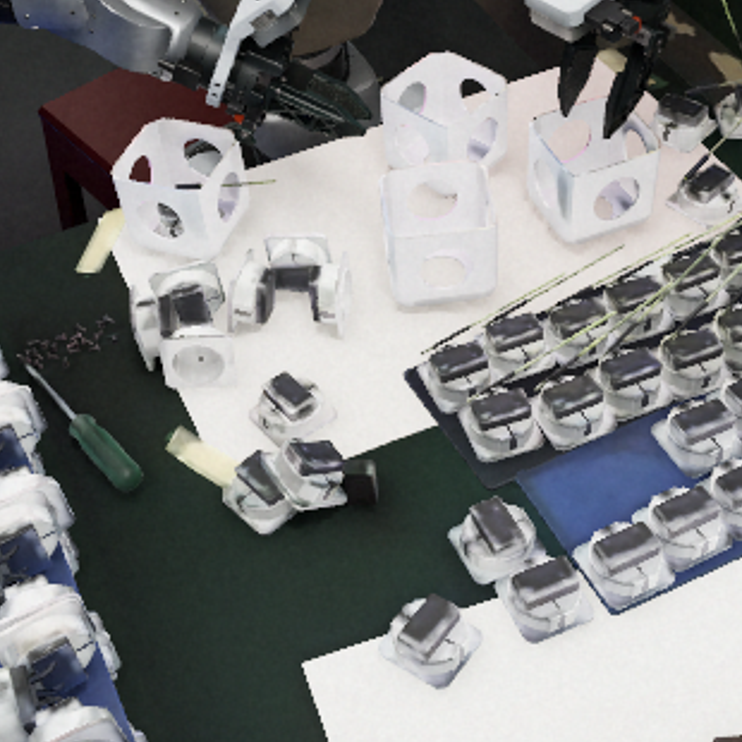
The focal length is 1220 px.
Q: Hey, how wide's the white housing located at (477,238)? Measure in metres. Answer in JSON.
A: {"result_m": 0.082}
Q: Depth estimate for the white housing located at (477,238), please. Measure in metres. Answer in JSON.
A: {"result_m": 0.875}
